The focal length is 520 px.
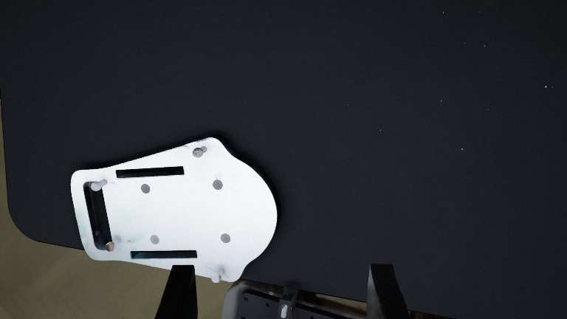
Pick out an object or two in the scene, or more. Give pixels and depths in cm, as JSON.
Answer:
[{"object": "white metal plate", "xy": [198, 210], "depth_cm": 65.3}]

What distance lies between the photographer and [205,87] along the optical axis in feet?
2.082

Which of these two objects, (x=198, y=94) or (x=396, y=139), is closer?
(x=396, y=139)

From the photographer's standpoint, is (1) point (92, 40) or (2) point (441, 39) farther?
(1) point (92, 40)

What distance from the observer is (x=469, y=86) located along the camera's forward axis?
0.561 m

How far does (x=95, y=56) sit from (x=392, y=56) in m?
0.370

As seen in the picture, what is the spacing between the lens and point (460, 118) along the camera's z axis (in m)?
0.571

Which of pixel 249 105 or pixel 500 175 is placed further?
pixel 249 105

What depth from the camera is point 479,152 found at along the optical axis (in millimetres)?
575

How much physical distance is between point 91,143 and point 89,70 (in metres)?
0.097

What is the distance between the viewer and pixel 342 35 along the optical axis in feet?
1.907

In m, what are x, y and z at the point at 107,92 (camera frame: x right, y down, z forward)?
(-0.227, -0.086, 0.669)

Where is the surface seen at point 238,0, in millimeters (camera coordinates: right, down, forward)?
(-52, -184, 600)

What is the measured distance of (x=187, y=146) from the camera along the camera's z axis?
2.086 ft

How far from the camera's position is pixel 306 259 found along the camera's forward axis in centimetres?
65.6

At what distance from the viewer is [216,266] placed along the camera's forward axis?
666mm

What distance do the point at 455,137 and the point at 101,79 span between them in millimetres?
441

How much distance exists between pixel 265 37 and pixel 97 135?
26.5cm
